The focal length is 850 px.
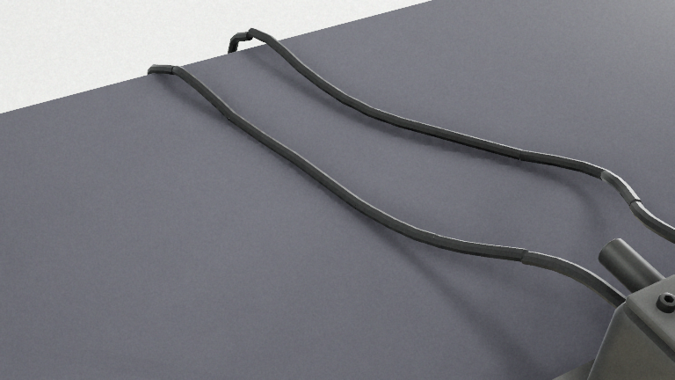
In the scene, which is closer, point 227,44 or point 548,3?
point 548,3

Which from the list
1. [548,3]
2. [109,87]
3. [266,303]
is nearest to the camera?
[266,303]

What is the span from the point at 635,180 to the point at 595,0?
0.151m

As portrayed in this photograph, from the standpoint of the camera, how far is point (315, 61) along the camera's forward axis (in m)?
0.396

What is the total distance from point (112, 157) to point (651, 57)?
0.258m

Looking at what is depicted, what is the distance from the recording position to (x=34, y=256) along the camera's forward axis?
294 mm

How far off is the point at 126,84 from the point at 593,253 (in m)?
0.210

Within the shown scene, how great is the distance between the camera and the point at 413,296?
0.945 ft

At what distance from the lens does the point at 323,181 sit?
32.6 cm

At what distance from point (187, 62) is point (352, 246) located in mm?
1369

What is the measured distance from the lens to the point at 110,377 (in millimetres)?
258

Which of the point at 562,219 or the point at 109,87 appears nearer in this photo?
the point at 562,219

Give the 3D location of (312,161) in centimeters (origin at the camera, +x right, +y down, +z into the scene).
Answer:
(-1.0, -1.1, 34.0)

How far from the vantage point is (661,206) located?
0.329 m

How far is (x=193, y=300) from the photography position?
0.282m

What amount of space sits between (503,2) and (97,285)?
26.7 centimetres

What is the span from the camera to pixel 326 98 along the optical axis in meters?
0.374

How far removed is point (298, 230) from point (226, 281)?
3.6cm

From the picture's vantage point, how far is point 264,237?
30.7 cm

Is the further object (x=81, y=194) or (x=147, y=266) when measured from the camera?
(x=81, y=194)

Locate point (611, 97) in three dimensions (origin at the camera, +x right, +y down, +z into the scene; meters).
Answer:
(0.124, -0.042, 0.384)

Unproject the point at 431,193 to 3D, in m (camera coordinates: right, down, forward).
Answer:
(0.036, 0.001, 0.329)

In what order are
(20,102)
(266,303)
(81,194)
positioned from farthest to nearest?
(20,102)
(81,194)
(266,303)
